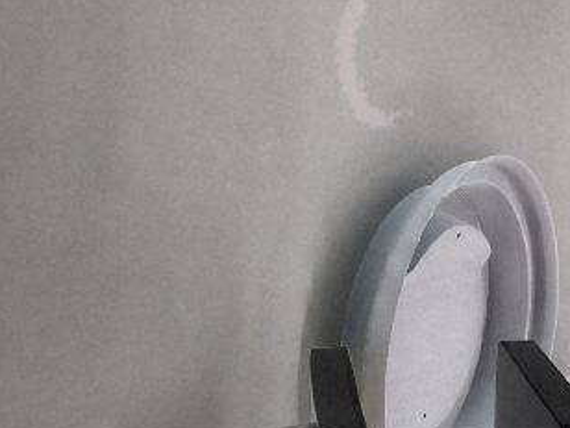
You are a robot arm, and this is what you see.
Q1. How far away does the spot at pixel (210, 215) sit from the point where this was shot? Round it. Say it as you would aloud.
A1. Sixteen centimetres.

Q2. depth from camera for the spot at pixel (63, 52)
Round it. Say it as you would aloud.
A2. Fourteen centimetres.

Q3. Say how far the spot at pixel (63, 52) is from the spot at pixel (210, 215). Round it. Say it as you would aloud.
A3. Four centimetres.

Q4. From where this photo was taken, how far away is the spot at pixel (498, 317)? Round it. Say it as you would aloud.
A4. Twenty-six centimetres.

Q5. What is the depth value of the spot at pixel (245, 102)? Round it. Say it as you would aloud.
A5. Seventeen centimetres.

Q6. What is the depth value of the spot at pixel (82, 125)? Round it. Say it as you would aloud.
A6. Fourteen centimetres.

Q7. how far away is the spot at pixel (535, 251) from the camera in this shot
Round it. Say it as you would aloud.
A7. Twenty-five centimetres.

